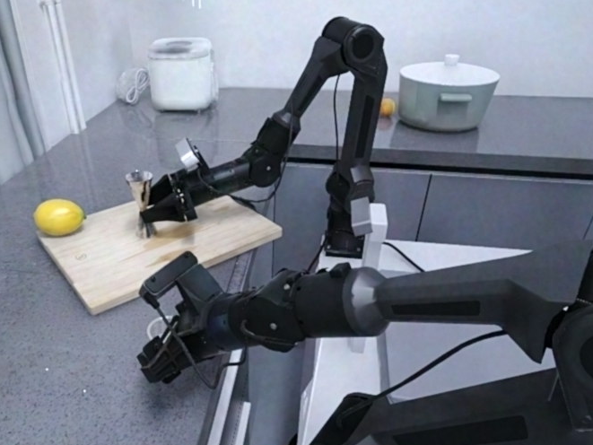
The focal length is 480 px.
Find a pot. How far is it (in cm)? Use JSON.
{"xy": [415, 112], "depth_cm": 132.7}
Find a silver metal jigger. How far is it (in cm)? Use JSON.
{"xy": [139, 187], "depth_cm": 80.8}
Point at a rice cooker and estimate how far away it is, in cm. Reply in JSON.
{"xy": [179, 83], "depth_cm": 148.6}
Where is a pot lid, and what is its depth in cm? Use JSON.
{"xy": [460, 76], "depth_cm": 125.8}
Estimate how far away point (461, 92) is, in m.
1.24
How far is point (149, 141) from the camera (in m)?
1.34
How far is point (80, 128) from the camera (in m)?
1.44
